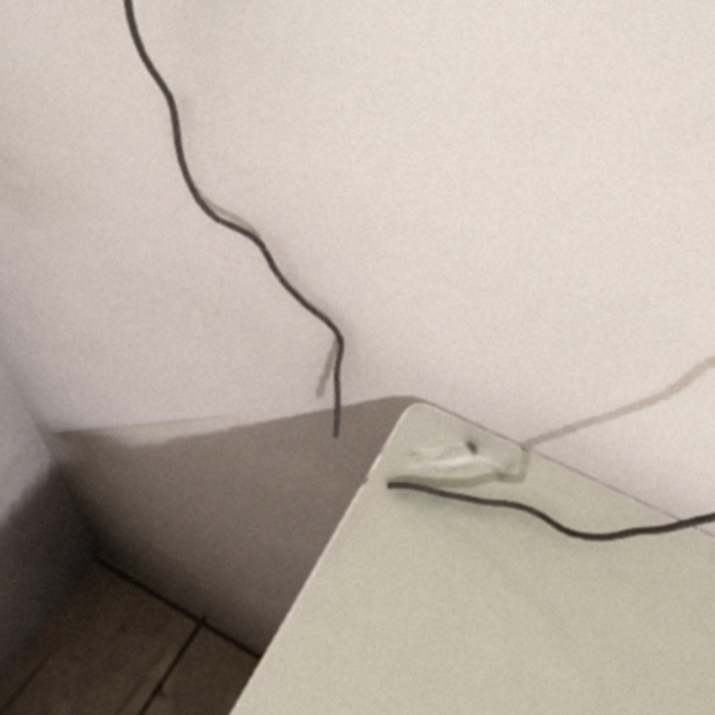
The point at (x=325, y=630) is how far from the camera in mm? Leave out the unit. 416
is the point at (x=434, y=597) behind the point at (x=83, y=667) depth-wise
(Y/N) N.
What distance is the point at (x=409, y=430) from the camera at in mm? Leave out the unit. 478
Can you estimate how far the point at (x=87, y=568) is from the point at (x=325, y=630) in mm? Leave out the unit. 852
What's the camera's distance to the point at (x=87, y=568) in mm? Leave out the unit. 1180
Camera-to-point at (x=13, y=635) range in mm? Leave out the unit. 1077
